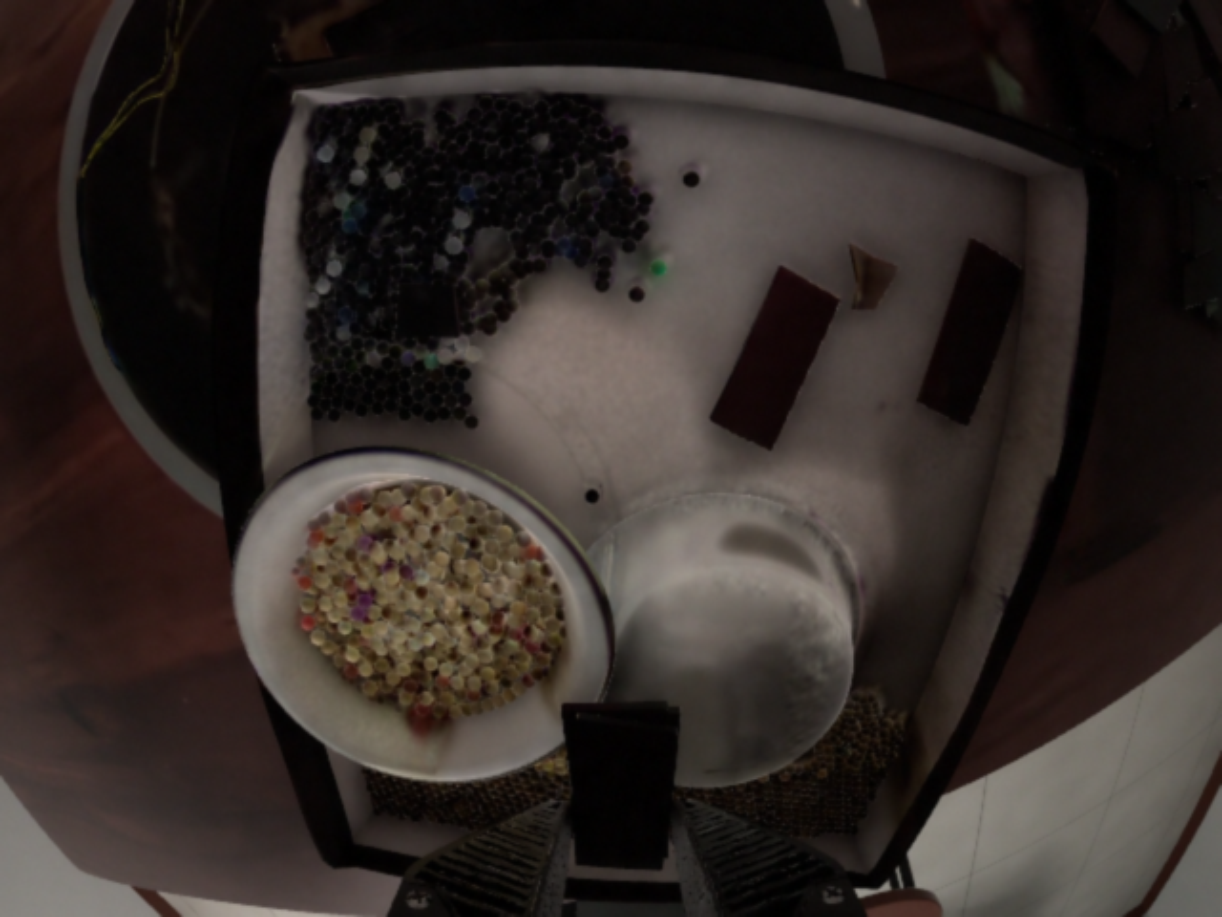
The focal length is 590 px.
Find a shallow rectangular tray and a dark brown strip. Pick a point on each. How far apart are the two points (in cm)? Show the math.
Shallow rectangular tray: pixel (636, 394), depth ~ 17.4 cm
Dark brown strip: pixel (764, 352), depth ~ 16.7 cm
Offset across the image ~ 4.0 cm
Depth offset = 17.4 - 16.7 = 0.7 cm
Distance = sqrt(offset across the image**2 + depth offset**2) = sqrt(4.0**2 + 0.7**2) = 4.1 cm
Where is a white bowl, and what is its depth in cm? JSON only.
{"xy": [268, 602], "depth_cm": 15.2}
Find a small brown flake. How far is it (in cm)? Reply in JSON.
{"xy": [871, 285], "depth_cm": 16.1}
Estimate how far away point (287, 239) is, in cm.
14.9
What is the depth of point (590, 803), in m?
0.122
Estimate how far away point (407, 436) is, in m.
0.178
